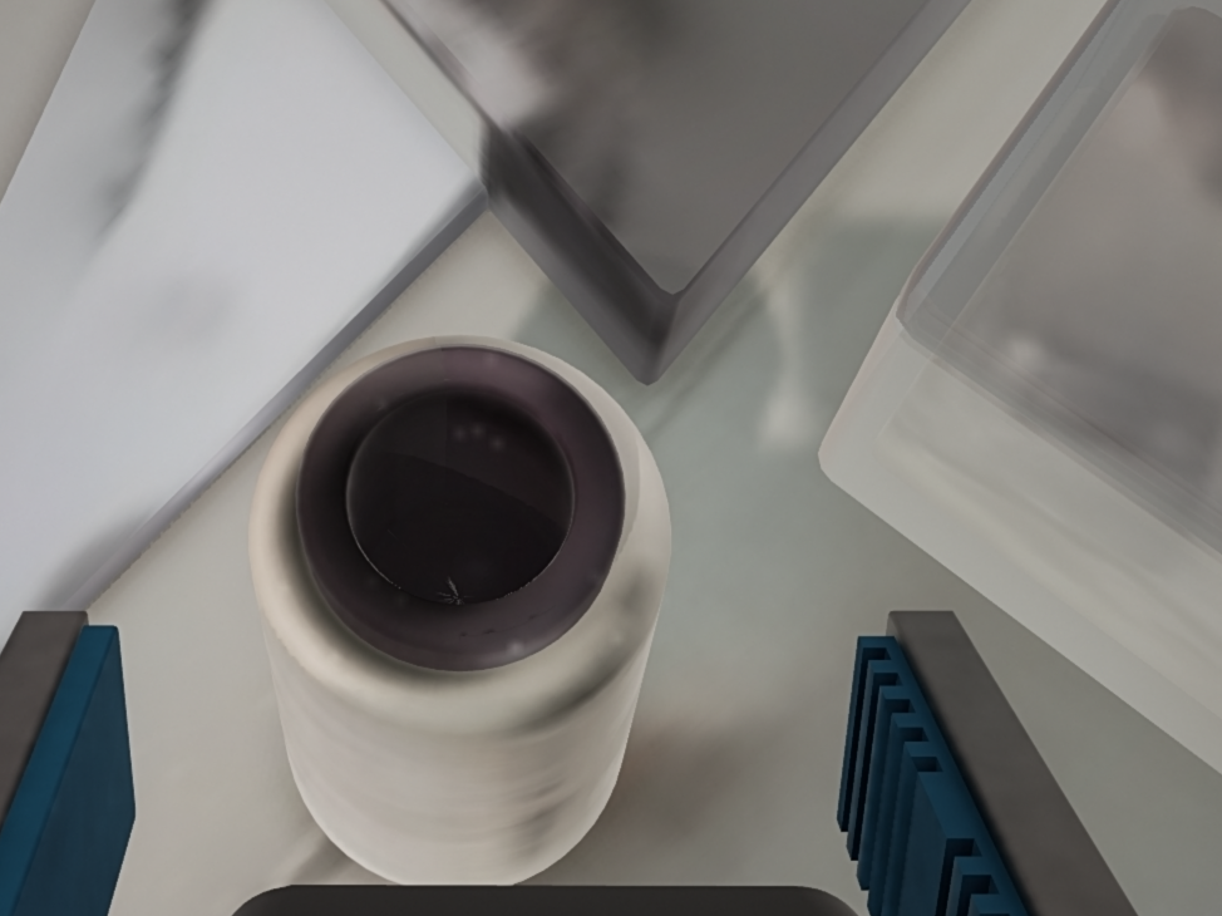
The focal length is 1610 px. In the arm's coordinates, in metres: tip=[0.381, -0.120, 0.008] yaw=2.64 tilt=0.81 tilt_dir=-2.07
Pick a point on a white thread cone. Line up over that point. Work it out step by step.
White thread cone: pixel (451, 492)
Going straight down, the gripper lands at: (484, 752)
Gap right in the image ~ -0.003 m
Gap up in the image ~ 0.035 m
Image right, in the arm's axes = (cos(yaw), sin(yaw)) = (cos(2.64), sin(2.64)) = (-0.877, 0.481)
Image up, in the arm's axes = (-sin(yaw), cos(yaw)) = (-0.481, -0.877)
Move = gap right * image right + gap up * image up = -0.003 * (-0.877, 0.481) + 0.035 * (-0.481, -0.877) = (-0.014, -0.032) m
New position = tip + move = (0.381, -0.120) + (-0.014, -0.032) = (0.367, -0.152) m
Length of the move = sqrt((-0.014)**2 + (-0.032)**2) = 0.035 m
Lined up before the move (within 0.02 m)? 0.035 >= 0.02, so no
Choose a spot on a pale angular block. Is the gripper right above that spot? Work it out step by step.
Pale angular block: pixel (275, 138)
Going straight down, the gripper lands at: (484, 752)
Gap right in the image ~ -0.036 m
Gap up in the image ~ 0.128 m
Image right, in the arm's axes = (cos(yaw), sin(yaw)) = (cos(2.64), sin(2.64)) = (-0.877, 0.481)
Image up, in the arm's axes = (-sin(yaw), cos(yaw)) = (-0.481, -0.877)
Move = gap right * image right + gap up * image up = -0.036 * (-0.877, 0.481) + 0.128 * (-0.481, -0.877) = (-0.030, -0.130) m
New position = tip + move = (0.381, -0.120) + (-0.030, -0.130) = (0.351, -0.250) m
Length of the move = sqrt((-0.030)**2 + (-0.130)**2) = 0.133 m
Lined up (within 0.02 m)? 0.133 >= 0.02, so no
